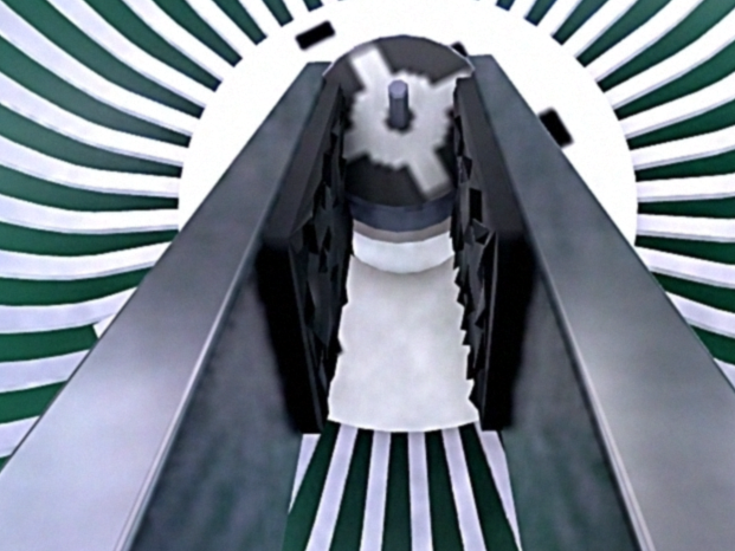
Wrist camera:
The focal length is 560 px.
the point at 27,207 depth value = 4.2 inches
camera depth of the point at 543,468 = 1.4 inches
distant one of the point at 495,101, the point at 717,235 = the point at 717,235
front-most of the point at 385,94, the point at 128,47 = the point at 385,94
